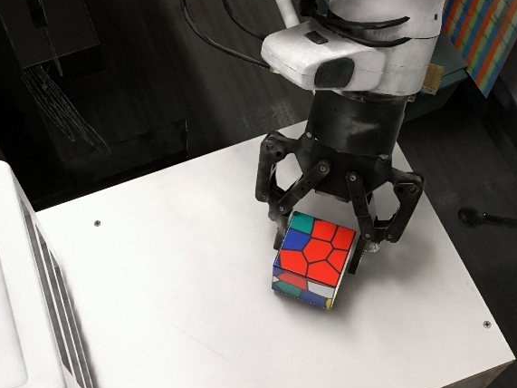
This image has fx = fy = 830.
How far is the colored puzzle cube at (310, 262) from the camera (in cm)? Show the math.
True size ~ 7.7 cm
Edge pixels: (297, 298), (325, 221)
Size in pixels = sqrt((325 - 297)**2 + (298 - 221)**2) = 82 px
Distance from the camera = focal length * true size / size in pixels = 830 * 7.7 / 82 = 77.9 cm
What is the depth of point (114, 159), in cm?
169.1
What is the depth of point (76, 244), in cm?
79.8
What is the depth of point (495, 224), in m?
1.689
